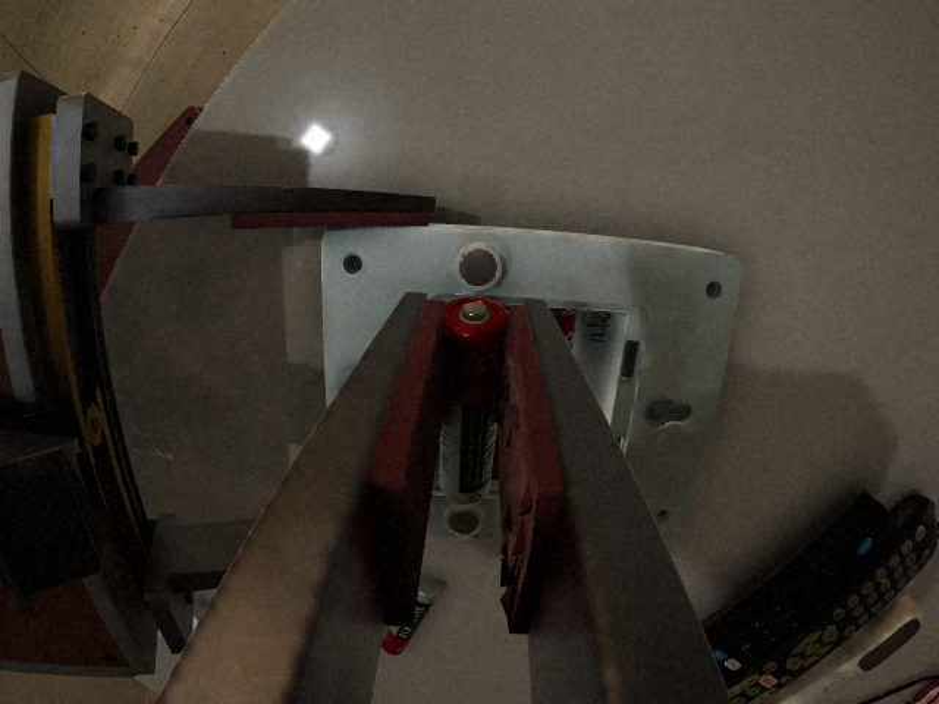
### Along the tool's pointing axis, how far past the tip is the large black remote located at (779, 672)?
0.015 metres

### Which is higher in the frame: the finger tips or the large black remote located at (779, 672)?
the finger tips

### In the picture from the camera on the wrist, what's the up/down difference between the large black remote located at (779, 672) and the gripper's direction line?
down: 0.177 metres

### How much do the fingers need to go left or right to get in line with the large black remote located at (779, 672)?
right: 0.152 metres

